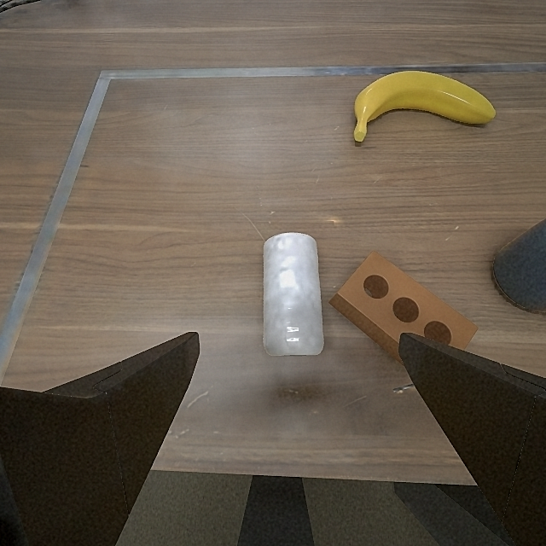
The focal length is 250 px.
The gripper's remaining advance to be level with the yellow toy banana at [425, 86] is 9.3 inches.
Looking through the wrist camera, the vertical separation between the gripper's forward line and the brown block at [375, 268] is 0.4 inches up.
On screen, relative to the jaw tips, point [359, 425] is lower.
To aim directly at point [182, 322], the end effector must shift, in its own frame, down.
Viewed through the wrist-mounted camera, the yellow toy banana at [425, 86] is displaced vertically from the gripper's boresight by 7.9 inches up.
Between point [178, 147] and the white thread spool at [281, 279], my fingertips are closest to the white thread spool at [281, 279].
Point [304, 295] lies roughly 3.4 inches from the fingertips.
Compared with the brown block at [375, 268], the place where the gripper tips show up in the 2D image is lower.
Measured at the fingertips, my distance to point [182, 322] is 6.4 inches.
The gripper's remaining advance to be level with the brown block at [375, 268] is 4.2 inches.
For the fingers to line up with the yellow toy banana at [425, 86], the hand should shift 6.4 inches right.
